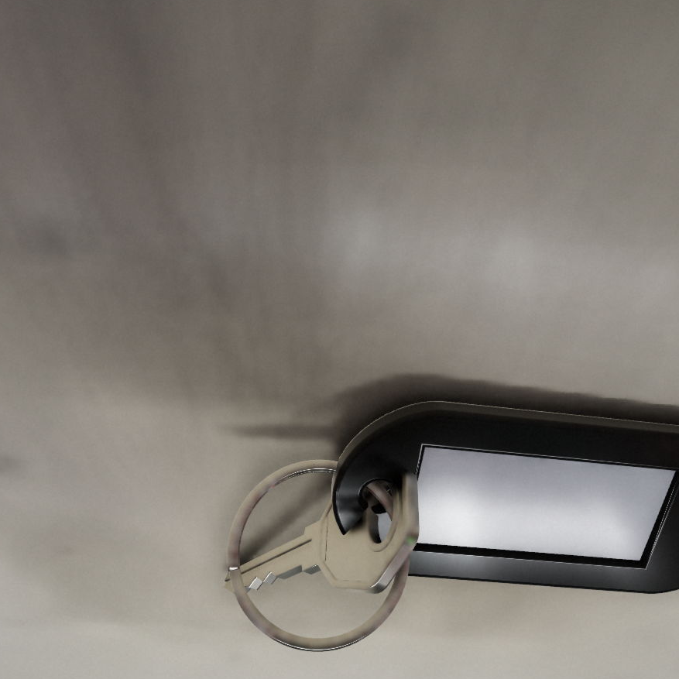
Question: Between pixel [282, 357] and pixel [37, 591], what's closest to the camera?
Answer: Pixel [282, 357]

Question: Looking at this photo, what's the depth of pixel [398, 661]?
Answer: About 105 mm

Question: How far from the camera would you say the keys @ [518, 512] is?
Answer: About 74 mm

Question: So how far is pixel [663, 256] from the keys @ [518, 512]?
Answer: About 32 mm

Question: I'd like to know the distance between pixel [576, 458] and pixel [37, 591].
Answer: About 77 mm

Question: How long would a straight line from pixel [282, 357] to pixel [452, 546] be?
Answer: About 30 mm

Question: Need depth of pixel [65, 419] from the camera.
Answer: About 74 mm

